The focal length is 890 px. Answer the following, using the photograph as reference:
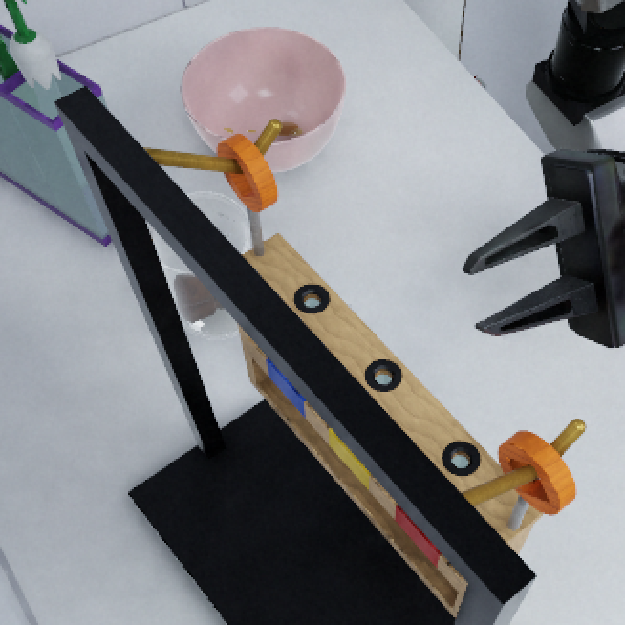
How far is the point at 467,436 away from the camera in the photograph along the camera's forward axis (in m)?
0.450

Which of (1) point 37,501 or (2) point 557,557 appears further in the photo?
(1) point 37,501

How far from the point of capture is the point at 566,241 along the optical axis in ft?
1.637

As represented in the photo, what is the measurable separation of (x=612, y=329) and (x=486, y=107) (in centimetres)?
48.3

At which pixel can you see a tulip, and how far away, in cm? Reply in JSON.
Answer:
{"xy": [23, 54], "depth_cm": 69.7}

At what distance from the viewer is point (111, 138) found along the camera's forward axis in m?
0.406

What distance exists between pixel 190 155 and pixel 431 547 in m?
0.241

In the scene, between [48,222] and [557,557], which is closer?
[557,557]

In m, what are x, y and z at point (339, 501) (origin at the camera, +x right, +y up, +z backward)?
(0.020, -0.146, -0.684)

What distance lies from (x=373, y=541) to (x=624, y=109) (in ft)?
2.004

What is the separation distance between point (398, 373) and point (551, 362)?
0.328 meters

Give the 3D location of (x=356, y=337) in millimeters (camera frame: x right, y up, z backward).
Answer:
(24, -14, -486)

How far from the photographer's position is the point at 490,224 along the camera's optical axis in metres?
0.842

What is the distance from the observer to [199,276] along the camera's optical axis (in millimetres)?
379

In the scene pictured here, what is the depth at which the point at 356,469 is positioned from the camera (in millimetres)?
524

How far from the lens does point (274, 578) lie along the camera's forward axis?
65.4 centimetres

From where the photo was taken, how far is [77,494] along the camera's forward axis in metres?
0.718

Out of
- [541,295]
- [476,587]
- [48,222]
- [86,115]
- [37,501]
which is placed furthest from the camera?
[48,222]
